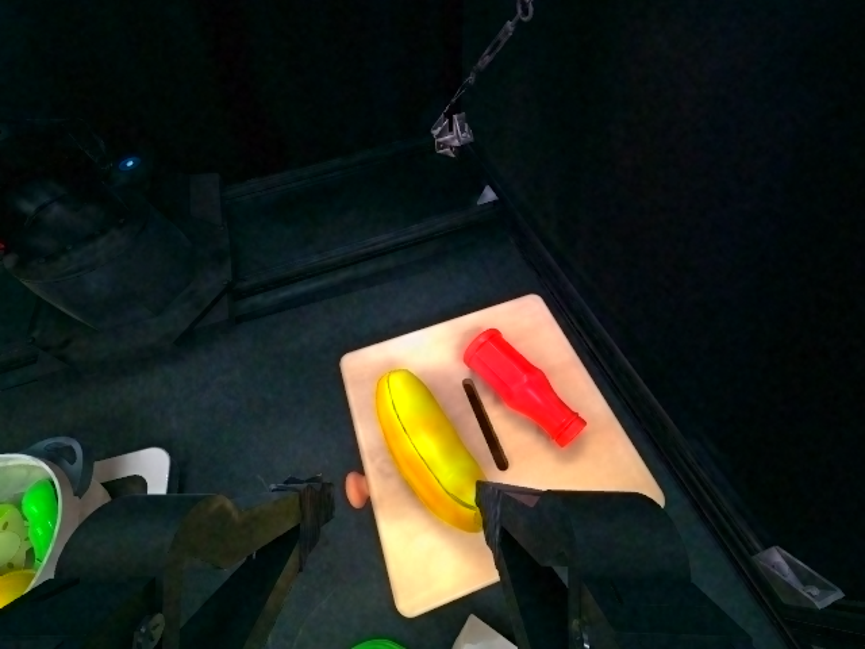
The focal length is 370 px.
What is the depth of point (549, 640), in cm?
8.6
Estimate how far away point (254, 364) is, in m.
0.38
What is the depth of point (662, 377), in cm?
30.9
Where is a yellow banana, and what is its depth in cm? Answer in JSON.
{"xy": [411, 433], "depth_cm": 18.6}
